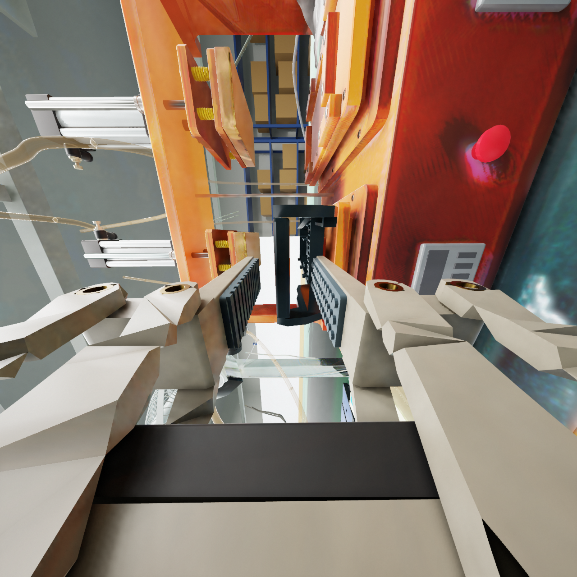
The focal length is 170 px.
Question: What is the depth value of the spot at (x=450, y=346)? Answer in a sentence.
Answer: The depth is 0.02 m.

Question: Can you tell how far the spot at (x=335, y=61) is from the camera? Tell me briefly.
Answer: Roughly 0.15 m.

Question: how far is the spot at (x=562, y=277) from the spot at (x=450, y=376) in real life
Answer in a sentence.
Answer: The distance is about 0.21 m.

Question: How far is the spot at (x=197, y=131) from me, looking through this camera? Tell me briefly.
Answer: Approximately 0.19 m.

Question: what's the real distance the spot at (x=335, y=61) to the spot at (x=197, y=131)
Tell me briefly.
Answer: About 0.15 m, straight-line.

Question: How far into the scene is the spot at (x=490, y=39), counting from the camera? Answer in a sentence.
Answer: It's 0.10 m away.

Question: Estimate the true distance between the spot at (x=327, y=202) and the spot at (x=450, y=346). Answer in a sentence.
Answer: They're about 0.34 m apart.

